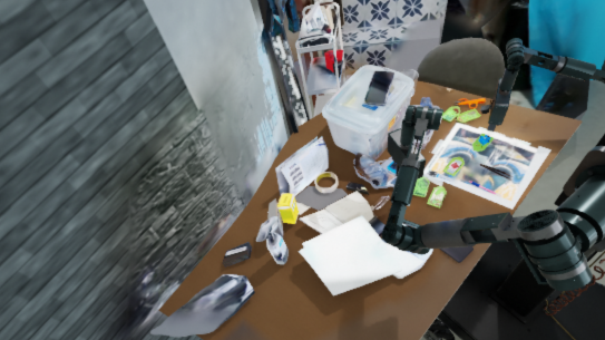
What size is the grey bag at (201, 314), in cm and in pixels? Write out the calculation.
Real span ≈ 30.7 cm
Edges: (175, 336), (247, 278)
Span in the image = √((247 − 175)² + (336 − 278)²) = 92 px
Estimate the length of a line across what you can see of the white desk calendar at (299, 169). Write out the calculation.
Real span ≈ 24.8 cm
Edges: (278, 188), (326, 147)
Span in the image = √((326 − 278)² + (188 − 147)²) = 63 px
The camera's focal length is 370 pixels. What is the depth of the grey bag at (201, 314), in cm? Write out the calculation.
Distance = focal length × real span ÷ span in the image = 370 × 30.7 ÷ 92 = 123.5 cm
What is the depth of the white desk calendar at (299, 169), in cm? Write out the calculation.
Distance = focal length × real span ÷ span in the image = 370 × 24.8 ÷ 63 = 145.7 cm
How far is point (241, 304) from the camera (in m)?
1.294
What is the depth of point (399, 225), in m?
0.994
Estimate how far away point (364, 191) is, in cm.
145.0
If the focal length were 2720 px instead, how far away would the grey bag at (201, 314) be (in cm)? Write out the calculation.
Distance = focal length × real span ÷ span in the image = 2720 × 30.7 ÷ 92 = 907.7 cm
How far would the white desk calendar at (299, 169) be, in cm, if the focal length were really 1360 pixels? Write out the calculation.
Distance = focal length × real span ÷ span in the image = 1360 × 24.8 ÷ 63 = 535.4 cm
